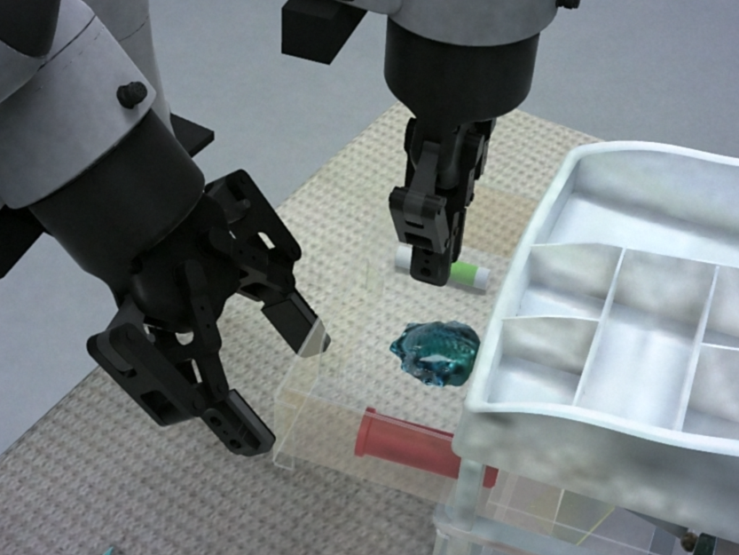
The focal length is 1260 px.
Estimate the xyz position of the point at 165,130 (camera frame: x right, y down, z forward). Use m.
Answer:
(-0.097, -0.070, 0.595)

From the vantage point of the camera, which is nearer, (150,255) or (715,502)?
(715,502)

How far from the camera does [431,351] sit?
26.82 inches

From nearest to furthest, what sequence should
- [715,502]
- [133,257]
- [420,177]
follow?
[715,502] → [133,257] → [420,177]

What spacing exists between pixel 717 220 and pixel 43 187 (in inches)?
14.49

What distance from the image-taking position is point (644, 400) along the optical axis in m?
0.605

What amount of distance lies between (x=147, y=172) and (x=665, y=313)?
0.273 meters

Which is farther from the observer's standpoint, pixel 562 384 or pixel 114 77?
pixel 562 384

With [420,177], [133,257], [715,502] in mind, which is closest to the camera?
[715,502]

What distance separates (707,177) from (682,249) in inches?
1.65

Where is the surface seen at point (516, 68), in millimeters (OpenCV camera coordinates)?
(70, -99, 598)

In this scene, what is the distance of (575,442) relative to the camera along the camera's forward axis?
54.9 cm

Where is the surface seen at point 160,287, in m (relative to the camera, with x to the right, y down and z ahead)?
(-0.099, 0.005, 0.595)

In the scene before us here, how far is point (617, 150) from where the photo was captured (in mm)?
697

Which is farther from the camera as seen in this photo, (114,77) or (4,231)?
(4,231)

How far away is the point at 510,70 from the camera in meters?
0.596

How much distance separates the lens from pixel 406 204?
0.615 metres

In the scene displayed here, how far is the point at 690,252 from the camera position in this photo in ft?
2.254

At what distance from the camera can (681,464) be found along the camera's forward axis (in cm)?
53.5

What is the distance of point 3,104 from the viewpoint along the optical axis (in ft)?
1.772

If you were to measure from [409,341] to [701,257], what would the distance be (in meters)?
0.166

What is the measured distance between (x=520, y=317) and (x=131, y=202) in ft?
0.627

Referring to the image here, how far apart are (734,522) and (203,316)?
261mm
